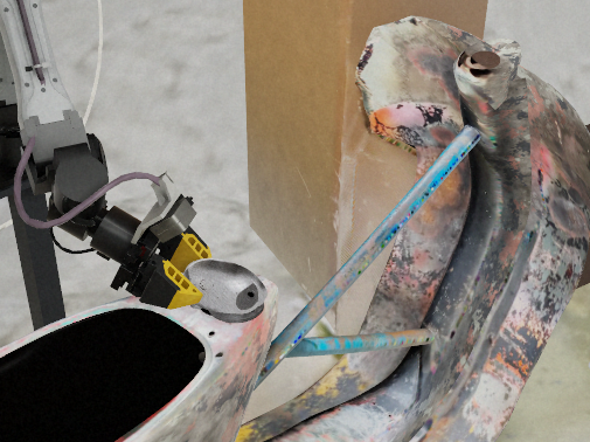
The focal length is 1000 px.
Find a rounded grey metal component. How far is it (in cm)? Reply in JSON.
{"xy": [231, 301], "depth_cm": 119.5}
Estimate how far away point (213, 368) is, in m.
1.16
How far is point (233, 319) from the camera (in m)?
1.21
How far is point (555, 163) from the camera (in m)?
1.51
